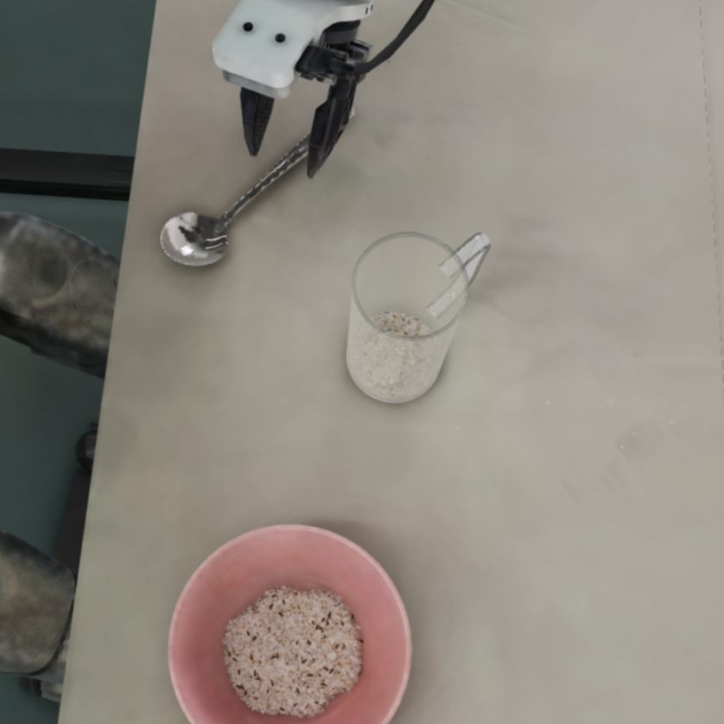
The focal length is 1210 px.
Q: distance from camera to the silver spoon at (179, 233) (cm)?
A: 80.1 cm, roughly.
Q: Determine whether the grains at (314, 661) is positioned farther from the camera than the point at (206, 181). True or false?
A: False
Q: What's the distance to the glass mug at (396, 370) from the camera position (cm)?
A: Approximately 71.2 cm.
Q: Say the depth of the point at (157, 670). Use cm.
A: About 71.8 cm.
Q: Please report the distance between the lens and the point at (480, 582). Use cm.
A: Its depth is about 74.5 cm.
